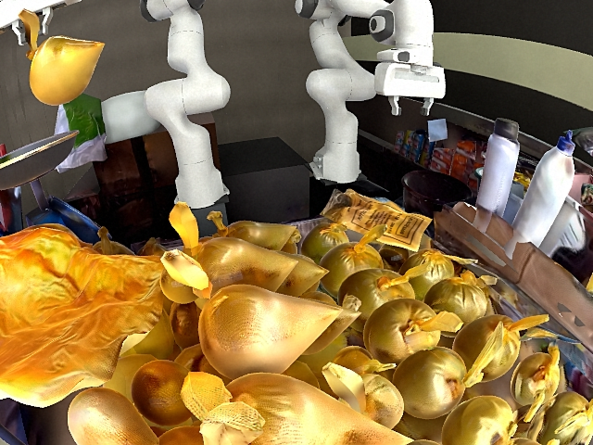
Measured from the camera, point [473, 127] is 0.864 m away.
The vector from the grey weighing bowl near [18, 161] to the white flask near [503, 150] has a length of 0.868 m.
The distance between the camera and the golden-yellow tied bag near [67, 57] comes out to 0.276 m.
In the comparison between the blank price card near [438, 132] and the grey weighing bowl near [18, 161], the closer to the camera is the grey weighing bowl.
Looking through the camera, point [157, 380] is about 0.219 m away.
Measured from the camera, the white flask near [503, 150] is 0.410 m away.
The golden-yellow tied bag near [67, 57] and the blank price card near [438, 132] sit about 1.237 m from each other.
